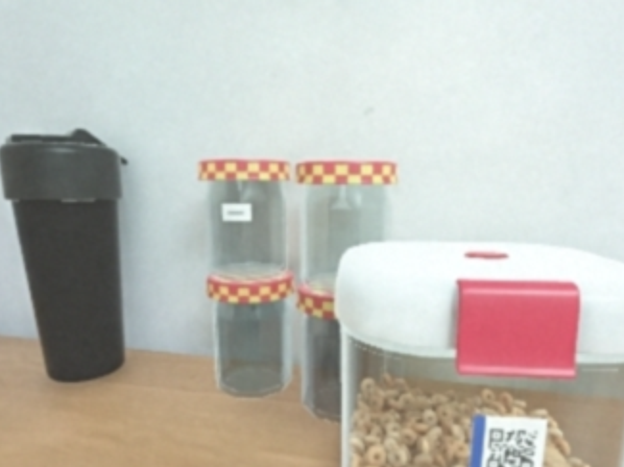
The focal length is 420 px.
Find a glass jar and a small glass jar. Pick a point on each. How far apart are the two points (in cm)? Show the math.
Glass jar: pixel (235, 254), depth ~ 33.1 cm
Small glass jar: pixel (267, 341), depth ~ 35.0 cm
Difference in the image plane ~ 7.6 cm
Depth difference = 35.0 - 33.1 = 1.9 cm
Distance = sqrt(difference in the image plane**2 + depth difference**2) = sqrt(7.6**2 + 1.9**2) = 7.8 cm
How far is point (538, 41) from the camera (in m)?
0.32
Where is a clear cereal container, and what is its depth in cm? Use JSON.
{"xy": [457, 381], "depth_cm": 17.5}
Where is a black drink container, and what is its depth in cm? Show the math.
Location: (58, 235)
Edges: (65, 200), (73, 382)
Apparent size = sqrt((73 - 65)**2 + (382 - 200)**2) = 182 px
Real size ~ 16.6 cm
Distance = focal length * real size / apparent size = 420 * 16.6 / 182 = 38.3 cm
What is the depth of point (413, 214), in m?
0.37
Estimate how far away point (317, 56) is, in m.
0.36
